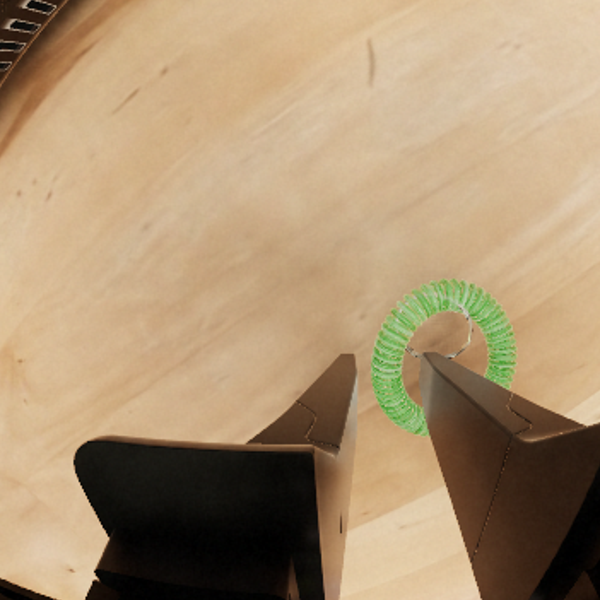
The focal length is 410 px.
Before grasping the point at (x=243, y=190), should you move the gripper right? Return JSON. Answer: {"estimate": false}
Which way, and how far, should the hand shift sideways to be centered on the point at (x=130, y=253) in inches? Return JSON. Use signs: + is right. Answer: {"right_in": -3}
